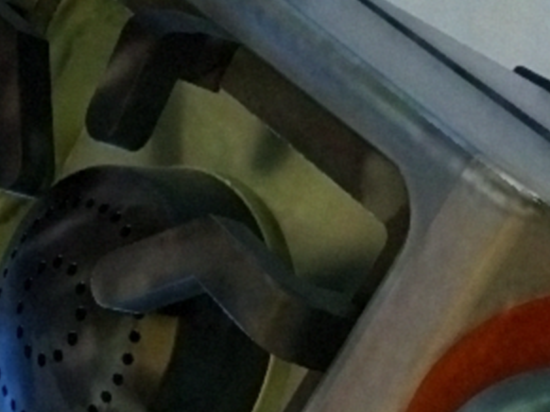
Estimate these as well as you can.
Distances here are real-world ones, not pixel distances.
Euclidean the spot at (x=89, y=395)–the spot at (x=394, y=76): 3.1 inches.
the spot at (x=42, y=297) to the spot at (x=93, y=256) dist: 0.5 inches.
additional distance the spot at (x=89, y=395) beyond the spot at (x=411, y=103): 1.5 inches.
